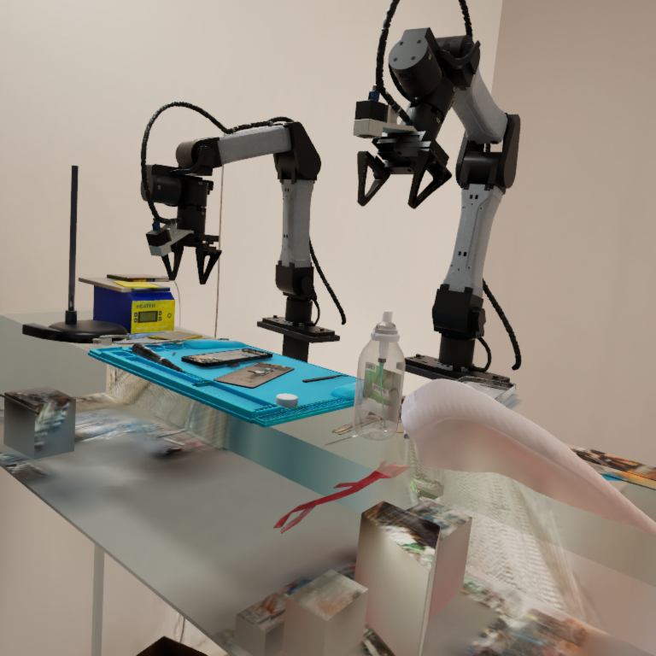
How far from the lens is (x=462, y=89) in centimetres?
97.7

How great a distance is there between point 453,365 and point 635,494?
1.564ft

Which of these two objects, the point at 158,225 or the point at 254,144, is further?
the point at 254,144

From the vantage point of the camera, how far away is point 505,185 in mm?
1118

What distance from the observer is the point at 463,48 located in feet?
3.02

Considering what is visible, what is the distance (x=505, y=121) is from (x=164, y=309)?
0.78m

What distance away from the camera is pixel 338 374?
1.12 m

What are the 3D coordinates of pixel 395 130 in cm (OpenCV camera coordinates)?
(9.4, -27.2, 87.9)

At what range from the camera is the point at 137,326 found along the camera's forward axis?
1.34 metres

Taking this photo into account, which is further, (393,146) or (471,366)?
(471,366)

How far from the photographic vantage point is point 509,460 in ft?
2.30

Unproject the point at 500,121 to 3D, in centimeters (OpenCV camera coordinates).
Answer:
(29.5, -35.4, 109.5)

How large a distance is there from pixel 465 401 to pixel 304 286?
81.3 centimetres

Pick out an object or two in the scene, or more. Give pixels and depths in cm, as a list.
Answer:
- clear bottle (378,423): 79.3 cm

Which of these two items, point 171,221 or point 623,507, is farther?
point 171,221

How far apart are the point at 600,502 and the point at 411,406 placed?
0.691 ft

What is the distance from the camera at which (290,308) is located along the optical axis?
1.48 metres

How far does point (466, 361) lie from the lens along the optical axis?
3.773 ft
